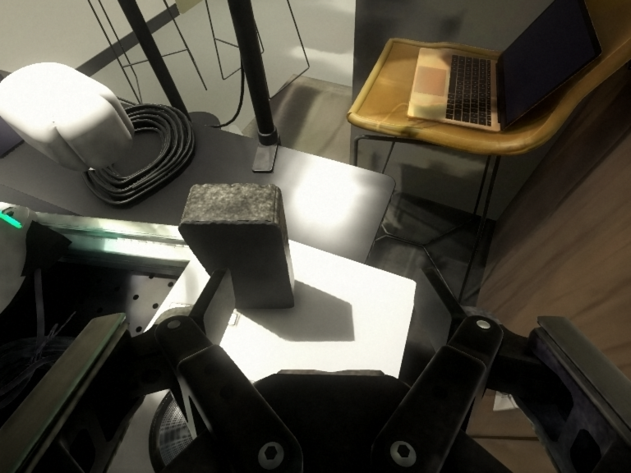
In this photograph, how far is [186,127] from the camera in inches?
18.99

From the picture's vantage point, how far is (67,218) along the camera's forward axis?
0.330 meters

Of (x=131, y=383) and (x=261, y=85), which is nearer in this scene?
(x=131, y=383)

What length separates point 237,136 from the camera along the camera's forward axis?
18.32 inches

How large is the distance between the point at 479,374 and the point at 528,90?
2.687 feet

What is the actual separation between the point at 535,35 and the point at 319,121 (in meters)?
1.304

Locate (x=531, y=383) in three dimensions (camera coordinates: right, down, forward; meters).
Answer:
(0.067, 0.045, 0.096)

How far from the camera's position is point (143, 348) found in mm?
98

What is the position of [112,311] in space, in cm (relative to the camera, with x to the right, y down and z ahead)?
(-20.5, 7.6, 31.4)

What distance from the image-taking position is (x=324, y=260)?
0.932ft

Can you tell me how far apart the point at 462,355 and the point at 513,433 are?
0.754m

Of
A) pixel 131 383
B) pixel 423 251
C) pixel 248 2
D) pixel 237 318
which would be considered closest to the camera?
pixel 131 383

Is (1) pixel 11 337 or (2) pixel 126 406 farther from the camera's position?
(1) pixel 11 337

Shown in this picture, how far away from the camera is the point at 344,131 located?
186.1 cm

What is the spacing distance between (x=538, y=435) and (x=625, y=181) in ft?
2.392

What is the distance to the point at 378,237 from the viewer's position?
1450 mm

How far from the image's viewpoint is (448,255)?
1.378 meters
